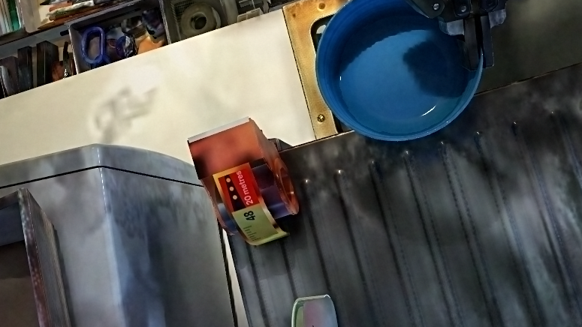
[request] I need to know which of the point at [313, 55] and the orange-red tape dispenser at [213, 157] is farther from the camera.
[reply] the point at [313, 55]
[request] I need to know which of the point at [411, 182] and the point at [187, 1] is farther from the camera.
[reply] the point at [187, 1]
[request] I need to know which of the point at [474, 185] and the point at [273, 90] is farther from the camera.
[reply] the point at [273, 90]
